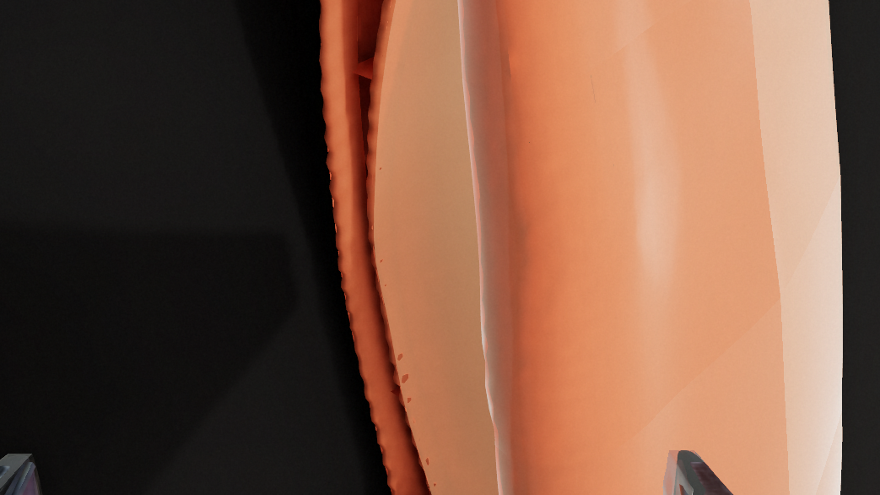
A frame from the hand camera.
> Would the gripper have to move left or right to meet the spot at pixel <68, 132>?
left
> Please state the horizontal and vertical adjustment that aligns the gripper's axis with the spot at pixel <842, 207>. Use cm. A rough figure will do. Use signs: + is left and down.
-8, 3
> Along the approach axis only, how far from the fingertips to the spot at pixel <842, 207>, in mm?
96
